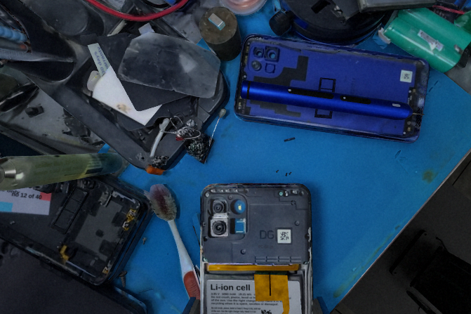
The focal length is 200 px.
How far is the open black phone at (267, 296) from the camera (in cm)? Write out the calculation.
True size ≈ 7.4 cm
Edges: (200, 296), (313, 296)
Apparent size = 313 - 200 = 113 px
Depth = focal length · true size / apparent size = 200 · 7.4 / 113 = 13.1 cm
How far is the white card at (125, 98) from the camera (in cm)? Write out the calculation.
True size ≈ 4.9 cm
Edges: (99, 79), (150, 118)
Apparent size = √((150 - 99)² + (118 - 79)²) = 64 px
Depth = focal length · true size / apparent size = 200 · 4.9 / 64 = 15.3 cm
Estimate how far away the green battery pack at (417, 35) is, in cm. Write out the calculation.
True size ≈ 7.0 cm
Edges: (389, 19), (459, 59)
Apparent size = √((459 - 389)² + (59 - 19)²) = 81 px
Depth = focal length · true size / apparent size = 200 · 7.0 / 81 = 17.3 cm
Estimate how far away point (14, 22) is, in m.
0.133
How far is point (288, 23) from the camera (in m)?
0.168
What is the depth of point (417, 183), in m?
0.192
